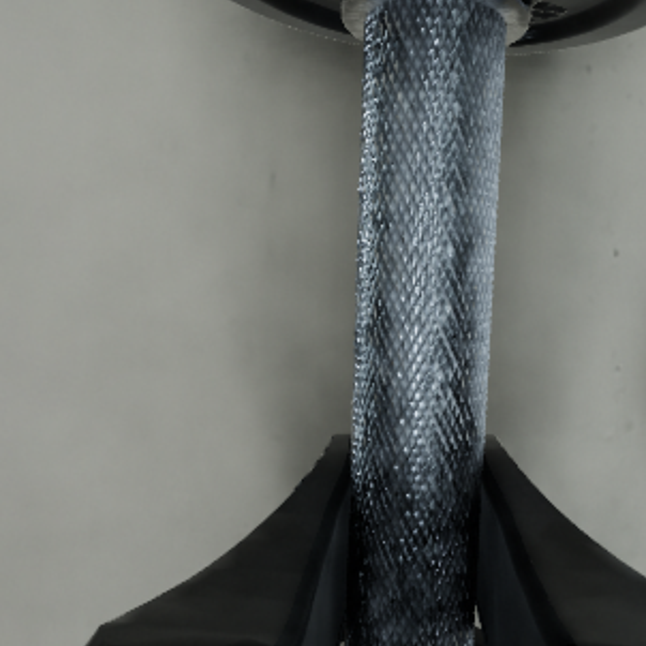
the depth at the silver dumbbell bar located at 411,35? No need to be exact. Say it as you would aloud.
eight centimetres
I want to know how far the spot at pixel 39,640 is from the camera. No need to be exact. Say it as you would aloud.
seventeen centimetres
Could you estimate how far the spot at pixel 339,623 is from the camera? No need to be exact. Say it as you would aloud.
ten centimetres
Need depth of the spot at pixel 3,529 from the camera. No need to be exact. Say it as you would aloud.
sixteen centimetres
If I drew a straight line from the spot at pixel 339,623 to the silver dumbbell bar located at 411,35, how long would it be? No need to be exact. Say it as you would aloud.
ten centimetres
Need depth of the spot at pixel 103,255 from the camera. No need to be exact. Say it as you would aloud.
fifteen centimetres
